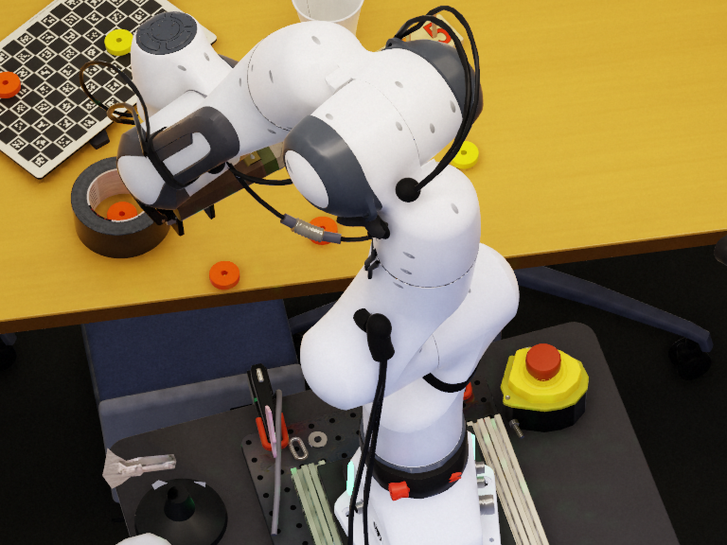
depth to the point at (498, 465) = 4.4 m.
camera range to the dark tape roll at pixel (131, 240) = 4.5 m.
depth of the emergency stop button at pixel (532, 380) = 4.5 m.
